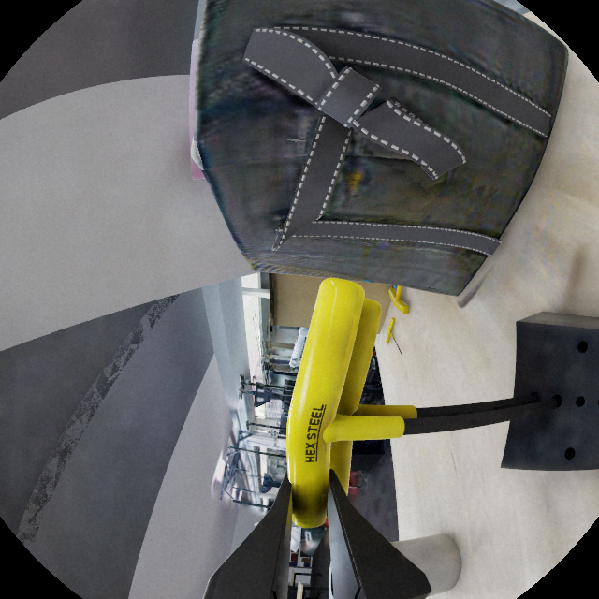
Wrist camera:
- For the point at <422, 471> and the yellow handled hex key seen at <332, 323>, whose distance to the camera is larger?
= point at <422, 471>
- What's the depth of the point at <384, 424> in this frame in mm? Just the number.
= 99
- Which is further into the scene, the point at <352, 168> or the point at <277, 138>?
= point at <352, 168>
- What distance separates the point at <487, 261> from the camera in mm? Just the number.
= 267
